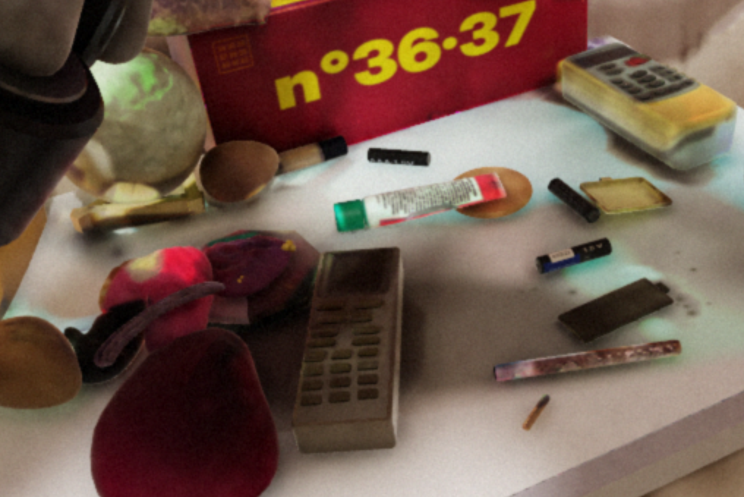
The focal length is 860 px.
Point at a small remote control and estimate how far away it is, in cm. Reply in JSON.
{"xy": [359, 414], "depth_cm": 38.3}
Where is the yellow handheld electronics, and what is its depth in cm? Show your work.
Pixel: (599, 81)
Endpoints: (627, 139), (670, 67)
Size in the image = √((670 - 627)² + (139 - 67)²) = 84 px
Physical size ≈ 6.1 cm
Depth = focal length · physical size / size in the image = 860 · 6.1 / 84 = 62.5 cm
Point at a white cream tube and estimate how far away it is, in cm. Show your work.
Pixel: (448, 200)
Endpoints: (363, 213), (502, 185)
Size in the image = √((502 - 363)² + (213 - 185)²) = 142 px
Physical size ≈ 8.8 cm
Depth = focal length · physical size / size in the image = 860 · 8.8 / 142 = 53.3 cm
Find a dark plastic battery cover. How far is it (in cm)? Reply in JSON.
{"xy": [579, 321], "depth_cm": 44.4}
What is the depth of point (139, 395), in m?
0.395
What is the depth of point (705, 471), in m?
1.282
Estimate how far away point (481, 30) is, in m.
0.624
